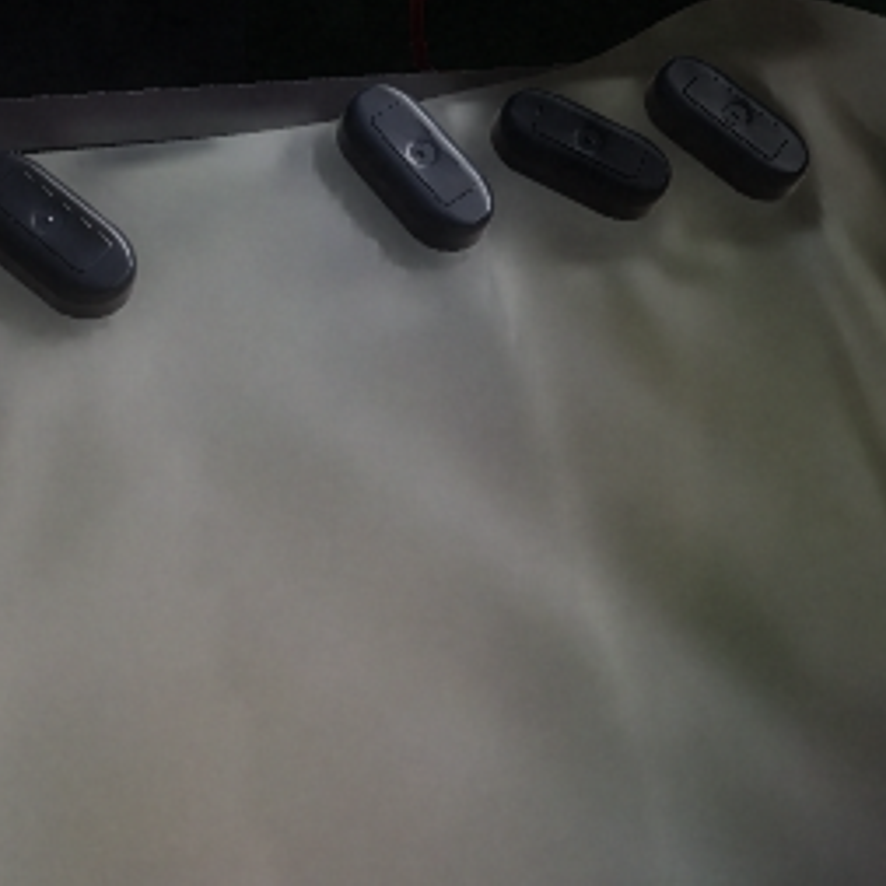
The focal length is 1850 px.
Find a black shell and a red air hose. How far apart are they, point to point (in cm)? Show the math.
Black shell: at (386, 141), depth ≈ 54.5 cm
Red air hose: at (414, 29), depth ≈ 108.9 cm
Difference in the image plane ≈ 10.0 cm
Depth difference = 108.9 − 54.5 = 54.4 cm
Total distance = √(difference in the image plane² + depth difference²) = √(10.0² + 54.4²) = 55.3 cm
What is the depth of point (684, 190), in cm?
58.0
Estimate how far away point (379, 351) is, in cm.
52.6
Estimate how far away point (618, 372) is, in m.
0.543
